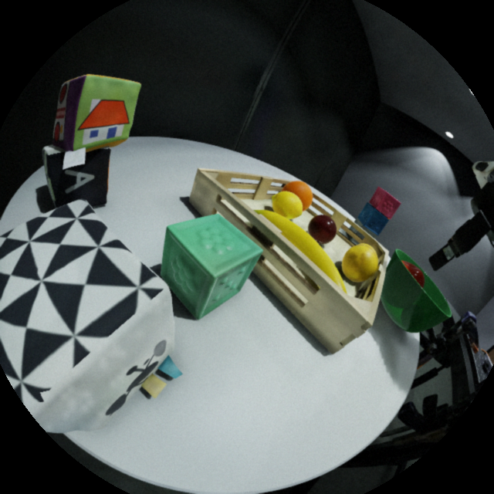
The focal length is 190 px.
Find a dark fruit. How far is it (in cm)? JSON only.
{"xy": [326, 229], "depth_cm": 28.6}
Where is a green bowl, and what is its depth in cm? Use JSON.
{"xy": [401, 299], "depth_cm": 19.1}
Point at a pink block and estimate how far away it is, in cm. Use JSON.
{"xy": [385, 202], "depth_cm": 35.1}
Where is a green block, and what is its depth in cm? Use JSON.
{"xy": [202, 248], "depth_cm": 12.3}
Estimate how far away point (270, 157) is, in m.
1.33
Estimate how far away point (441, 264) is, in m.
0.15
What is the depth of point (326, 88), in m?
1.11
